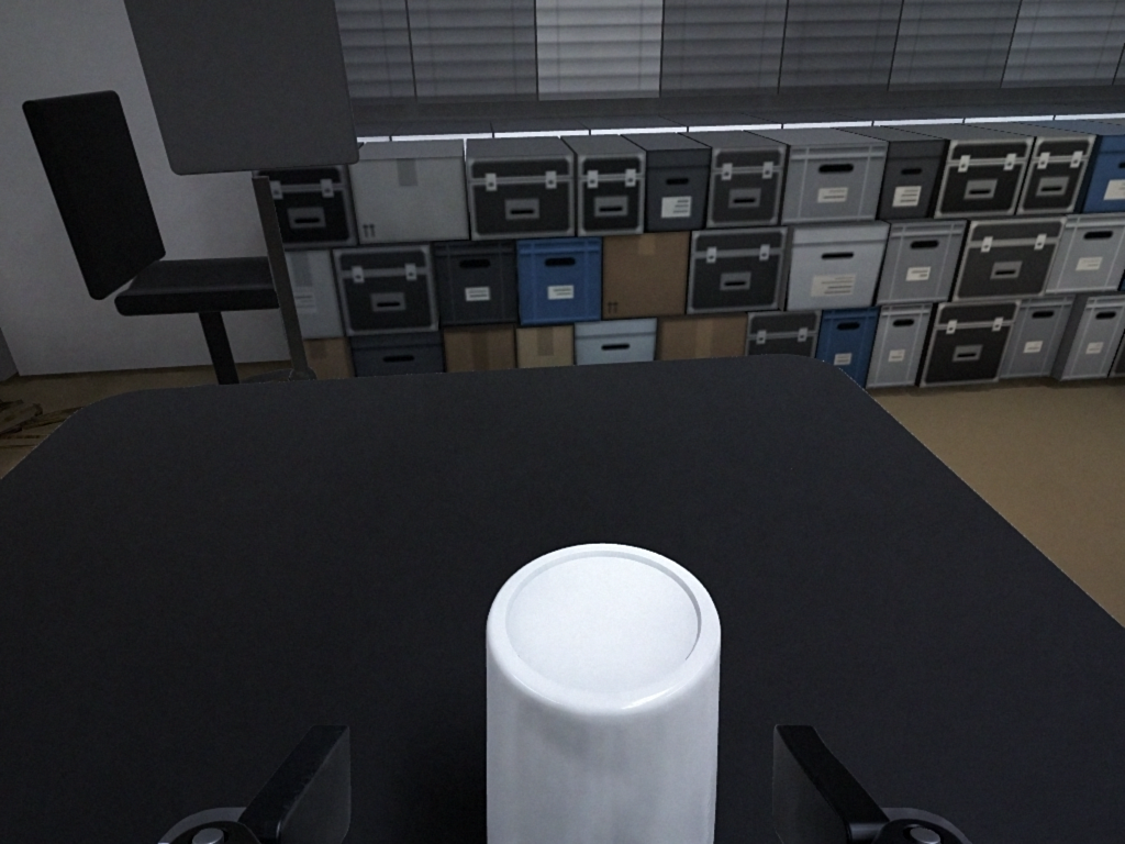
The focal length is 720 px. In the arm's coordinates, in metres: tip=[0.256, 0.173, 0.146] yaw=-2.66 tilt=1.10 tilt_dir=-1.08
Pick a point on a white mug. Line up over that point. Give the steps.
White mug: pixel (624, 773)
Spot straight below the gripper: below the image
Error right in the image ≈ 0.016 m
Error up in the image ≈ 0.020 m
Image right, in the arm's axes = (cos(yaw), sin(yaw)) = (cos(-2.66), sin(-2.66)) = (-0.886, -0.463)
Image up, in the arm's axes = (-sin(yaw), cos(yaw)) = (0.463, -0.886)
Move = error right × image right + error up × image up = 0.016 × (-0.886, -0.463) + 0.020 × (0.463, -0.886) = (-0.005, -0.025) m
Target = tip + move = (0.256, 0.173) + (-0.005, -0.025) = (0.251, 0.148) m
Distance to move = √((-0.005)² + (-0.025)²) = 0.025 m
Already lined up (within 0.02 m)? 0.025 ≥ 0.02, so no
